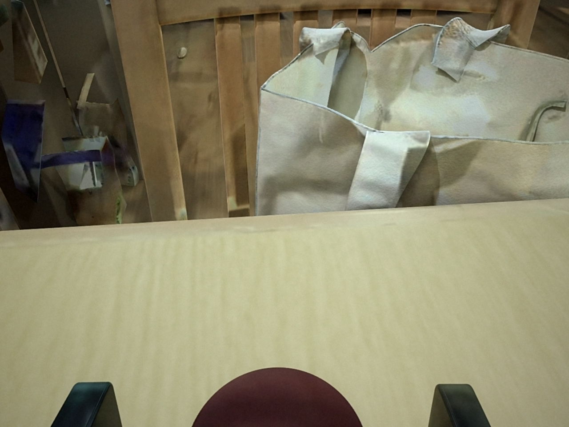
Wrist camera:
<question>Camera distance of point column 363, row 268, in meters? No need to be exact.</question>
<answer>0.26 meters</answer>
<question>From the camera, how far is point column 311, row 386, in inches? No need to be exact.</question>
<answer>4 inches</answer>
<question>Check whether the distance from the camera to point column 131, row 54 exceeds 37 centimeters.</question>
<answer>yes</answer>
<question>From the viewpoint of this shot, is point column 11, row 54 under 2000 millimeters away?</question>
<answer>yes</answer>
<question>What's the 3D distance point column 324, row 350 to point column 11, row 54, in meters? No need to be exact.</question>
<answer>1.18 meters</answer>
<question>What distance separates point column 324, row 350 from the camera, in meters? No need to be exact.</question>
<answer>0.22 meters</answer>
